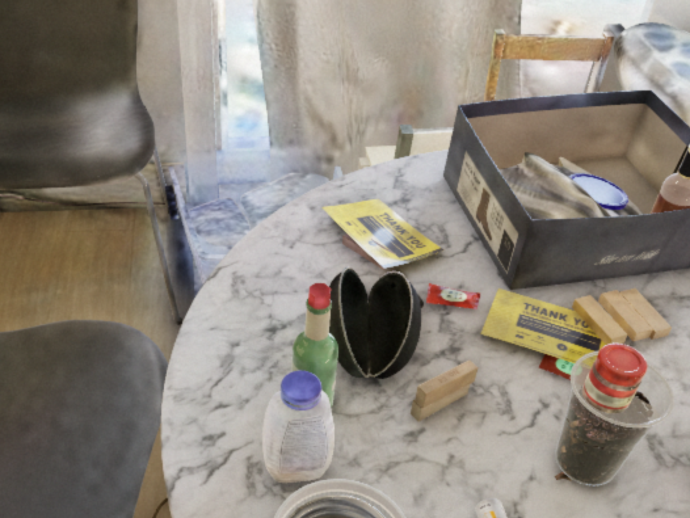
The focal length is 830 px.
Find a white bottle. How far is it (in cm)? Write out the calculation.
Location: (306, 457)
Opposite edges: (262, 436), (334, 436)
Size in pixels = 334 − 262 = 72 px
True size ≈ 7.2 cm
Distance from the camera = focal length × true size ÷ size in pixels = 830 × 7.2 ÷ 72 = 83.0 cm
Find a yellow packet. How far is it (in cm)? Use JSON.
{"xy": [416, 247], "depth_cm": 112.9}
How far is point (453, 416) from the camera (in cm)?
93.7
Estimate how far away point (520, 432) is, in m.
0.923
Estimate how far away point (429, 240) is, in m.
1.143
